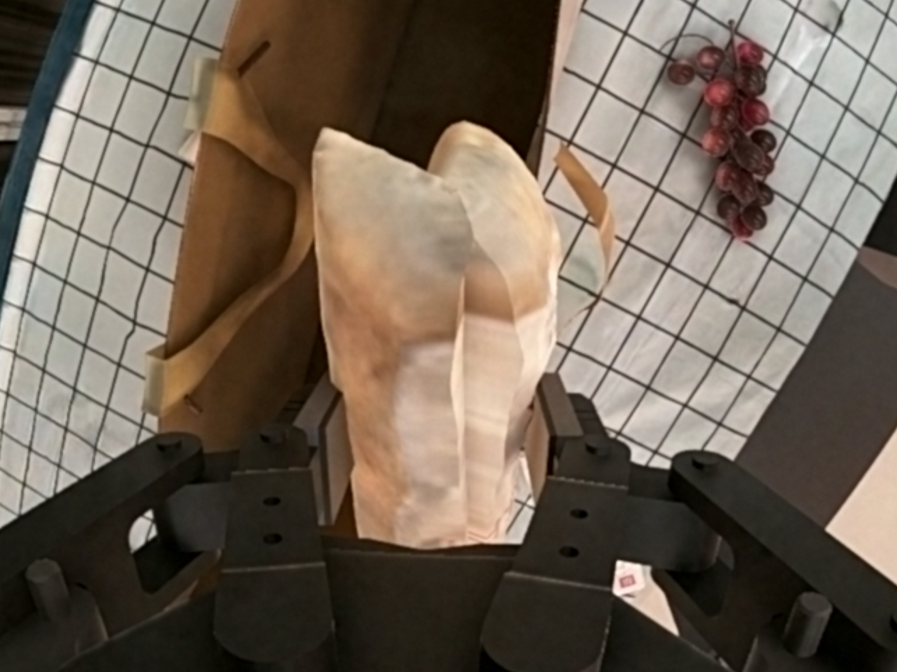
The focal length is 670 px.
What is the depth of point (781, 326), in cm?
51.9
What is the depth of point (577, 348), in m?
0.532
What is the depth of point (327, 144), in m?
0.124
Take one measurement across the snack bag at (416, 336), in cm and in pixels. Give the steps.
Real span: about 4.7 cm
Edges: (325, 341), (554, 329)
Span in the image = sqrt((554 - 325)^2 + (341 - 329)^2) = 229 px
